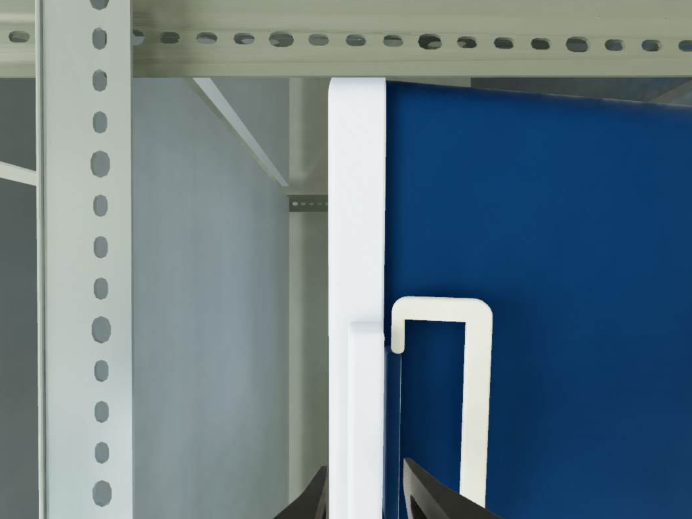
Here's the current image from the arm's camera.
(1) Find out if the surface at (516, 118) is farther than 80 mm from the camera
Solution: Yes
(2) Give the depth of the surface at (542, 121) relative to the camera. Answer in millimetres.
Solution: About 184 mm
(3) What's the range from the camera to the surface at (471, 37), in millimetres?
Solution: About 169 mm
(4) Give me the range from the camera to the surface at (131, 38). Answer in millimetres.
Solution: About 149 mm
